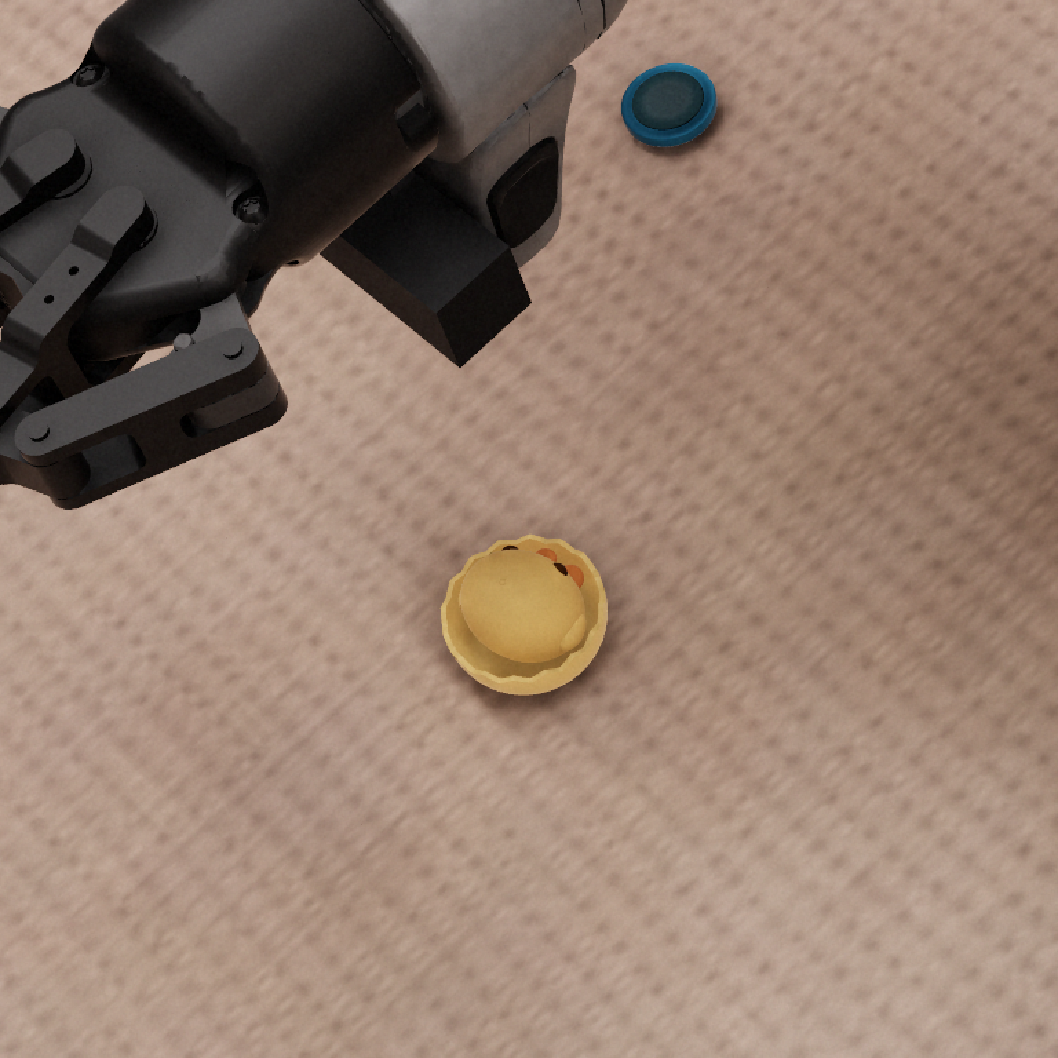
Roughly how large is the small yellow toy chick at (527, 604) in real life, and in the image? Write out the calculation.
Physical span ≈ 3.4 cm
Endpoints: (459, 604), (583, 604)
Span in pixels = 583 - 459 = 124 px
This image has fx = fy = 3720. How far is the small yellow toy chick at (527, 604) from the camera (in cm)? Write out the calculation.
Distance = focal length × physical span / span in pixels = 3720 × 3.4 / 124 = 102.0 cm
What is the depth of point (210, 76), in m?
0.848
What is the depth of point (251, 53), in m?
0.850
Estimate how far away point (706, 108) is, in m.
1.120
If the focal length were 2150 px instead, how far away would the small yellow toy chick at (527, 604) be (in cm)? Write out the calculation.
Distance = focal length × physical span / span in pixels = 2150 × 3.4 / 124 = 59.0 cm
